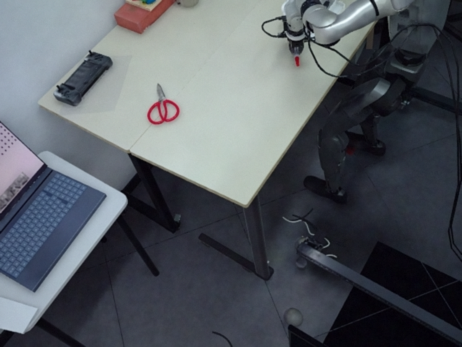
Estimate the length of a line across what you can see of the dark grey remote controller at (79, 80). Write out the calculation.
Real size ~ 21.0 cm
Endpoints: (61, 101), (102, 55)
Size in pixels = sqrt((102 - 61)**2 + (101 - 55)**2) = 62 px
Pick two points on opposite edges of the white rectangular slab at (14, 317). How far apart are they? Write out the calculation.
Real size ~ 7.7 cm
Endpoints: (11, 331), (19, 303)
Size in pixels = sqrt((19 - 11)**2 + (331 - 303)**2) = 29 px
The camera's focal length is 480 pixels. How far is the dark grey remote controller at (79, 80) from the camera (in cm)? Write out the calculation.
Depth = focal length * real size / size in pixels = 480 * 21.0 / 62 = 162.6 cm
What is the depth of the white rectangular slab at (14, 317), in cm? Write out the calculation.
Depth = focal length * real size / size in pixels = 480 * 7.7 / 29 = 127.4 cm
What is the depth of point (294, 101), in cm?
144.8
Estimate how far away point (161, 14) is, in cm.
173.5
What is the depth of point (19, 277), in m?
1.41
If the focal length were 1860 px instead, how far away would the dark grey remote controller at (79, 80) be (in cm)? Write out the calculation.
Depth = focal length * real size / size in pixels = 1860 * 21.0 / 62 = 630.0 cm
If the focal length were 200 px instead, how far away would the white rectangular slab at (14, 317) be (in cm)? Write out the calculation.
Depth = focal length * real size / size in pixels = 200 * 7.7 / 29 = 53.1 cm
